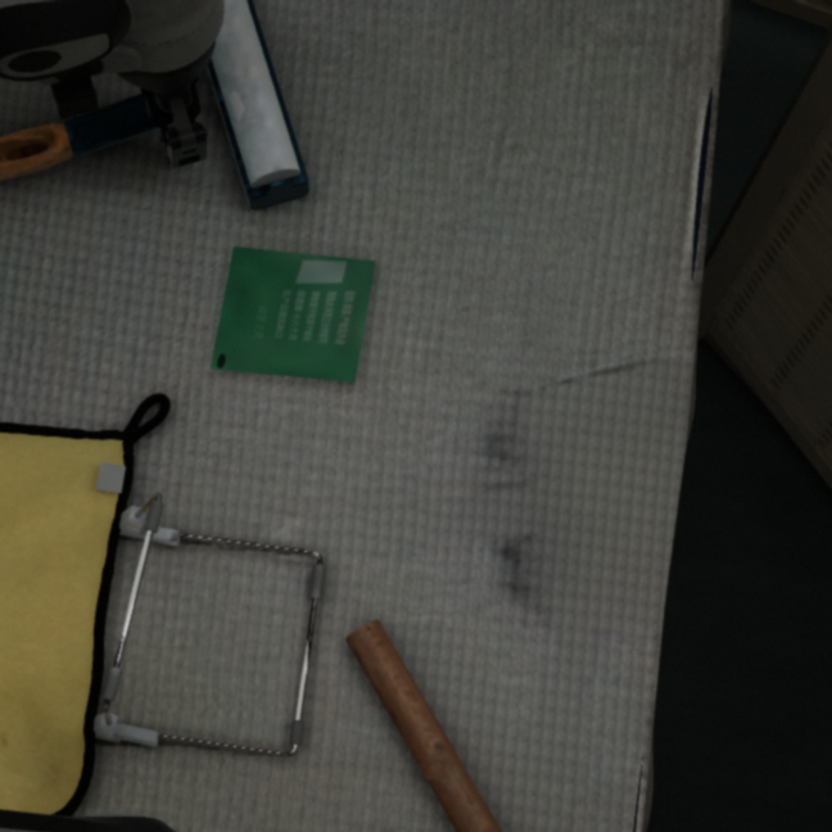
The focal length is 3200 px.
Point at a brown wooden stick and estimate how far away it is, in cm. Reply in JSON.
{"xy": [394, 692], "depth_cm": 210.9}
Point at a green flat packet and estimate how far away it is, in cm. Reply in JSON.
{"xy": [322, 299], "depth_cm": 219.6}
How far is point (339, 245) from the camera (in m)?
2.212
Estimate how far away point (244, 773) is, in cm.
211.9
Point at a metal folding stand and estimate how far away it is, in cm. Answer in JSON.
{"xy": [150, 533], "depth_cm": 201.8}
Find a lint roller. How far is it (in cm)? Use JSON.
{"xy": [249, 130], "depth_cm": 218.0}
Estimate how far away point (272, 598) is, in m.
2.149
